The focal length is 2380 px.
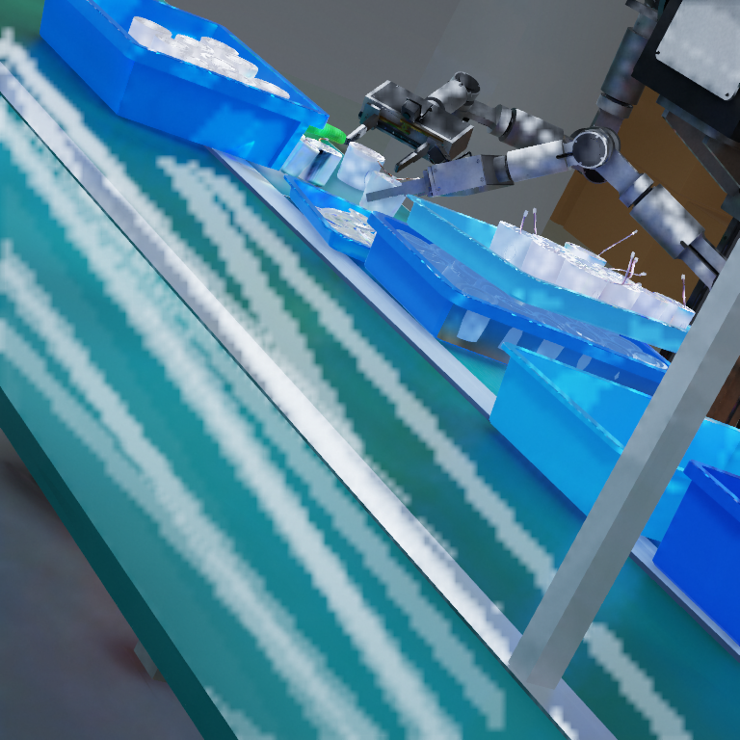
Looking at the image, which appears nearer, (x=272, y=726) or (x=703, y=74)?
(x=272, y=726)

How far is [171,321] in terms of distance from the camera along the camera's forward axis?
2355 millimetres

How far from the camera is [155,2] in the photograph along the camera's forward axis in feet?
11.75

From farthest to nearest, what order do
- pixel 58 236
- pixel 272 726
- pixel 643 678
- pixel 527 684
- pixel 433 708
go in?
pixel 58 236 > pixel 643 678 > pixel 527 684 > pixel 433 708 > pixel 272 726

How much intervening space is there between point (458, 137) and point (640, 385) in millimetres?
813

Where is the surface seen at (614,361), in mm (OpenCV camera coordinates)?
(301, -10, 2932)

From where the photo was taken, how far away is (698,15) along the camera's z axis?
357.0 cm

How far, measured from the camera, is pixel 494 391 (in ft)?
9.02

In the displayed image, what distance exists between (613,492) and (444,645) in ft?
0.58

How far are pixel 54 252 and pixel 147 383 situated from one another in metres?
0.32

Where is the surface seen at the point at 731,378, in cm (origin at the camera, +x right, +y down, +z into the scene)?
(56.8, 1.3, 373.6)

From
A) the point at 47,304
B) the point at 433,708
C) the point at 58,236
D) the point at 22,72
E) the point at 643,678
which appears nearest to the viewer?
the point at 433,708

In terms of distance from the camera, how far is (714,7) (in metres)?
3.54

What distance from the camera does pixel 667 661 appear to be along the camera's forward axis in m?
2.09

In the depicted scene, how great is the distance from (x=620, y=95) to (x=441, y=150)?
68.0 centimetres

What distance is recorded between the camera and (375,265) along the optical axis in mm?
2997

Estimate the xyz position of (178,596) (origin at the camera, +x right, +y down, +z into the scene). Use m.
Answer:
(-0.134, 0.159, 1.672)

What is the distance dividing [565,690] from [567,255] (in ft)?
3.85

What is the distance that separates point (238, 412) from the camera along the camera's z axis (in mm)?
2168

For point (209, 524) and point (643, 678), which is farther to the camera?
point (643, 678)

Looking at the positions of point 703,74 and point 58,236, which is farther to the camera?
point 703,74

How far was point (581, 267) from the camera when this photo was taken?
115.70 inches

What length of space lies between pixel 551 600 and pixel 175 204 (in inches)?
45.58
